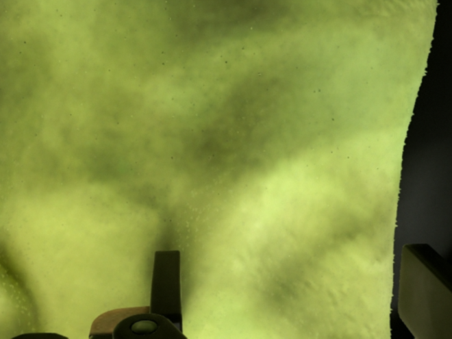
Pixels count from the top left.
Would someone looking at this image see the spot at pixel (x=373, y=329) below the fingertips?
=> Yes.
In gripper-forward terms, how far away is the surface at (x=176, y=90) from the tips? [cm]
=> 0.8 centimeters.
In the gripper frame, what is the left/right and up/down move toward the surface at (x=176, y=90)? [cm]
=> Shift 3.0 centimeters to the left and 5.0 centimeters up.
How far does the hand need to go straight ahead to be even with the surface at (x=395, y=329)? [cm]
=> Estimated 2.9 centimeters.
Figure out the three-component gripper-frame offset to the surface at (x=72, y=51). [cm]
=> 5.8 centimeters to the left, 6.1 centimeters up and 0.9 centimeters forward.
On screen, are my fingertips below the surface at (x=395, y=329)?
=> No.
